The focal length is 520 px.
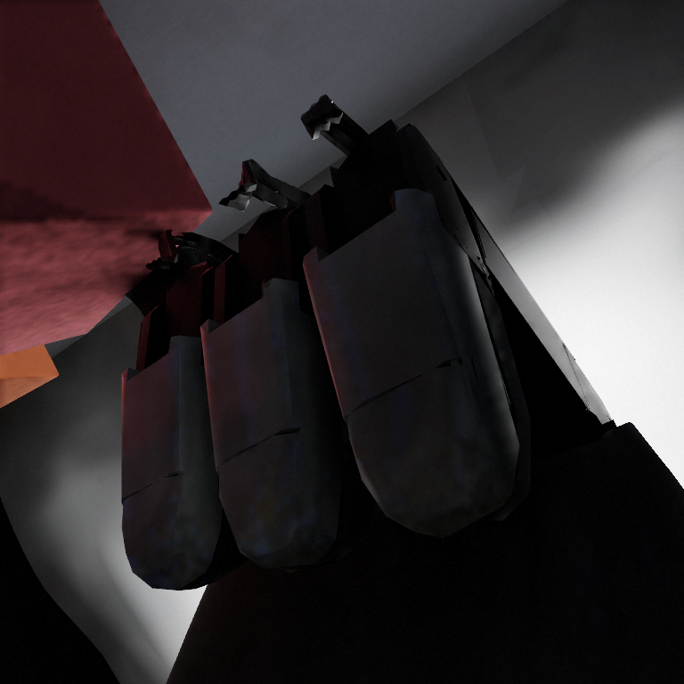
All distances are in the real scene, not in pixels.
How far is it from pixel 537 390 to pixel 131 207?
71 mm

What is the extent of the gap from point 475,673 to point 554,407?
0.039 metres

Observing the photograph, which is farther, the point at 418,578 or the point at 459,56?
the point at 459,56

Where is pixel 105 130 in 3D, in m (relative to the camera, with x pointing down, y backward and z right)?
(-0.036, -0.089, -0.041)

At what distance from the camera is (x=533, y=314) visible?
0.250ft

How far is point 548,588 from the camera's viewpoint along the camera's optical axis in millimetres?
58

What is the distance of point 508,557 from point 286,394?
3.5cm

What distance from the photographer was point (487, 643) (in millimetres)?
58

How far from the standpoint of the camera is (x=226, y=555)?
0.211ft

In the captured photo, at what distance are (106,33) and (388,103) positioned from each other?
0.240m

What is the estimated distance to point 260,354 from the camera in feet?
0.191

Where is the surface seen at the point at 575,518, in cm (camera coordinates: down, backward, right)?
(2.2, -6.4, 2.9)

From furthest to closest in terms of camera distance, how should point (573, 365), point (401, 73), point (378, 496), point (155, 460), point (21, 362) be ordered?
point (401, 73)
point (21, 362)
point (573, 365)
point (155, 460)
point (378, 496)

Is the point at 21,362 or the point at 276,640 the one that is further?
the point at 21,362

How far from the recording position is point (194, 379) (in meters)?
0.070

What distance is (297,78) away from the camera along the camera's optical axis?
0.237m

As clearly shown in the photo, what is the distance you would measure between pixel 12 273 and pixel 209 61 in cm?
14.8

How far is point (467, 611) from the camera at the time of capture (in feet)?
0.205

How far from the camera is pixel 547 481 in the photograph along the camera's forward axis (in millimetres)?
70

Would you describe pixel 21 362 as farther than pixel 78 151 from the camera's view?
Yes

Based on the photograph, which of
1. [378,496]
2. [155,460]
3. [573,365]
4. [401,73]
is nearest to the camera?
[378,496]

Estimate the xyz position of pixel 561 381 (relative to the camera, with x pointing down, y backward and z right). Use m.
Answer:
(0.006, -0.075, 0.032)

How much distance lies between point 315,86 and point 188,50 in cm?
8.1
